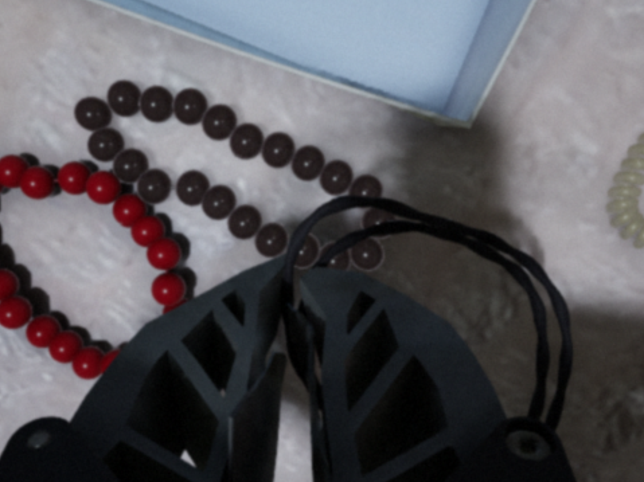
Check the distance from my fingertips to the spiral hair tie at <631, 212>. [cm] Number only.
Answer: 10.6
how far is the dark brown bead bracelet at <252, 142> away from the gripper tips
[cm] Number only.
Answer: 6.3
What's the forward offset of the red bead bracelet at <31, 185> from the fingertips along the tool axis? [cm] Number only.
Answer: 5.7
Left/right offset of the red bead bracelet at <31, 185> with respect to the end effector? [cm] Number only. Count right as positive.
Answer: -7.7
